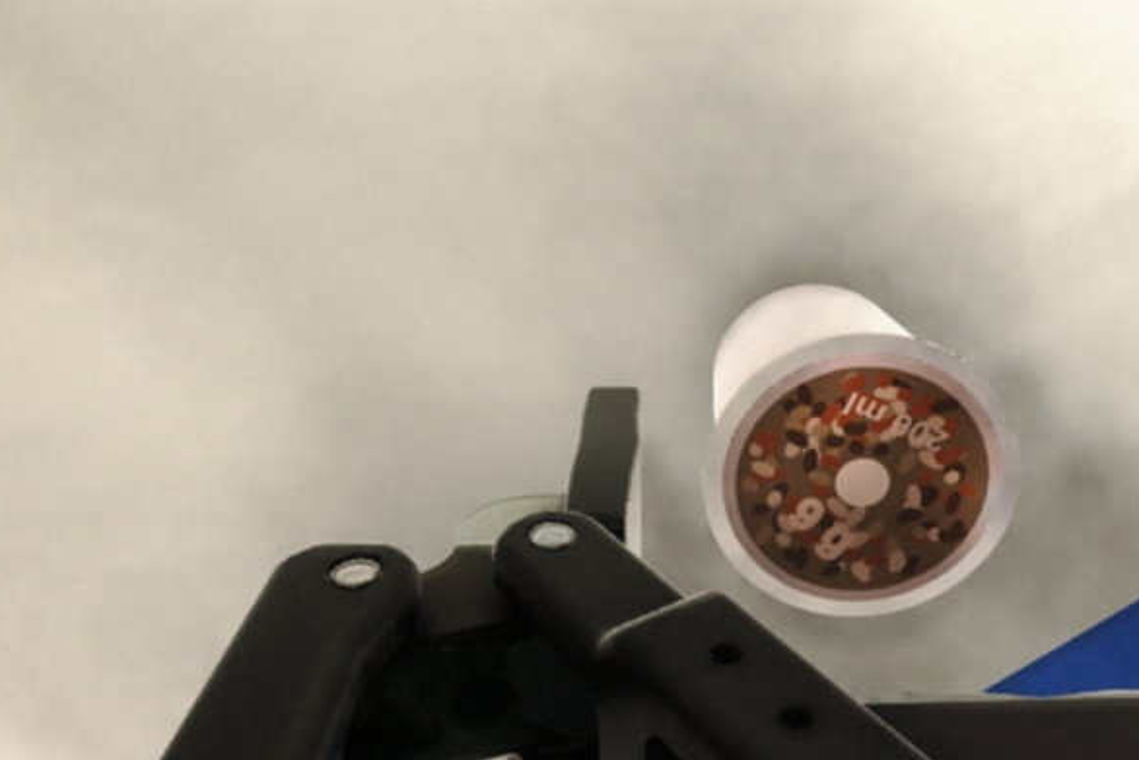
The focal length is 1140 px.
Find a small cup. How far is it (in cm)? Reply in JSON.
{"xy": [860, 496], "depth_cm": 16.6}
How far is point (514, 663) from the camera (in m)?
0.112
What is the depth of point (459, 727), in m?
0.112
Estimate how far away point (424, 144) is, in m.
0.195
